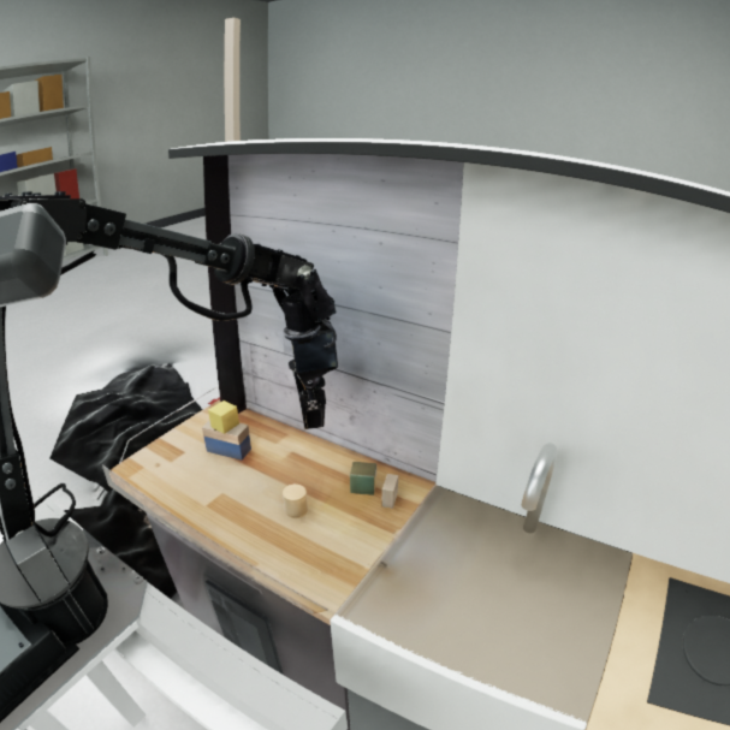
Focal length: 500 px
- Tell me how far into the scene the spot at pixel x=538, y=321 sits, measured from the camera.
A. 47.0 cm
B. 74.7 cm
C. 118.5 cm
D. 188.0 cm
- A. 47.0 cm
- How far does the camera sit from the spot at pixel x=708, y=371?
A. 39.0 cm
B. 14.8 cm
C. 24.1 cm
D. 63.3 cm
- A. 39.0 cm
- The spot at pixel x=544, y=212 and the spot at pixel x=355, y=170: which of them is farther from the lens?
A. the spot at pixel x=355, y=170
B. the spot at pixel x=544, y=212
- A. the spot at pixel x=355, y=170
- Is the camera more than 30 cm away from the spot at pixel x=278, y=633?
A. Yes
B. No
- A. Yes
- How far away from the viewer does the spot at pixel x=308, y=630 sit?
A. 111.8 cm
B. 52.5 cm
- B. 52.5 cm
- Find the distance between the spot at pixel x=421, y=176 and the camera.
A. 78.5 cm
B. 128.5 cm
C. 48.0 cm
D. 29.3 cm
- C. 48.0 cm
